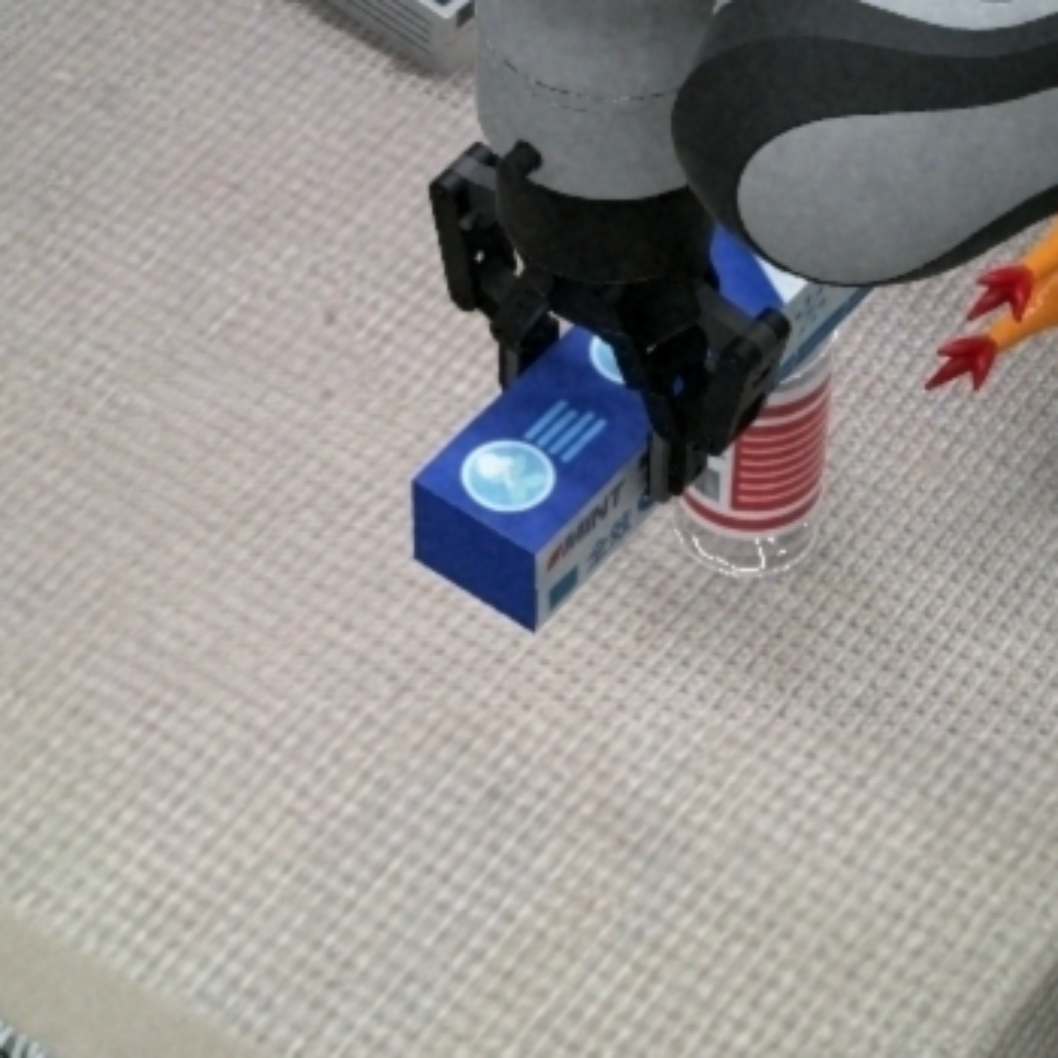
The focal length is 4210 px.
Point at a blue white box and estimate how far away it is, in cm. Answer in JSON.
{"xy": [539, 518], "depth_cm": 143.8}
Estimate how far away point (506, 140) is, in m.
1.340
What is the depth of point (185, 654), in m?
1.794
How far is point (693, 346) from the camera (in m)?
1.435
